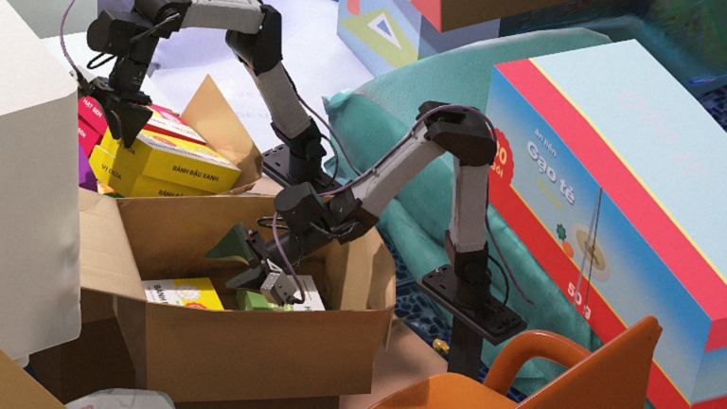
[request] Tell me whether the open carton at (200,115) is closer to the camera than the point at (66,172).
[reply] No
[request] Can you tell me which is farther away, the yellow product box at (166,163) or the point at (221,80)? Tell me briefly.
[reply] The point at (221,80), I'd say.
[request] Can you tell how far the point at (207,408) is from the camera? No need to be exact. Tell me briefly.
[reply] About 4.6 meters.
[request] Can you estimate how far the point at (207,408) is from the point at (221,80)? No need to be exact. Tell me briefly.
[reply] I get 1.3 meters.
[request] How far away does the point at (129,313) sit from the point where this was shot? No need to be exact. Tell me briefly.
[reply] About 4.5 meters from the camera.
